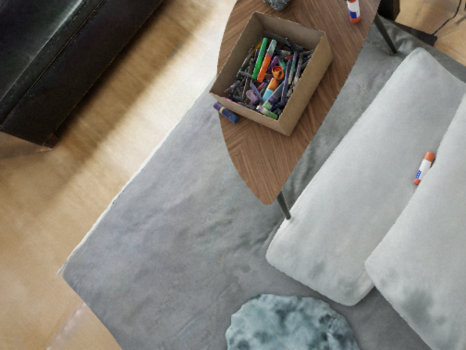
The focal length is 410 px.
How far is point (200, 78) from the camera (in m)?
2.257
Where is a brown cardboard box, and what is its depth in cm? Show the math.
Position in the image: (231, 71)
Opposite edges: (247, 117), (299, 24)
Size in pixels = √((299 - 247)² + (117 - 24)²) = 107 px
True size ≈ 25.4 cm
Depth = focal length · true size / size in pixels = 410 · 25.4 / 107 = 97.3 cm
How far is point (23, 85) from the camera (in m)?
2.023
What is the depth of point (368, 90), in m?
1.517
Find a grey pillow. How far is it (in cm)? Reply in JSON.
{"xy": [440, 235], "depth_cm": 111.9}
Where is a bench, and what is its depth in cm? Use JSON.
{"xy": [38, 41], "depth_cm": 200.1}
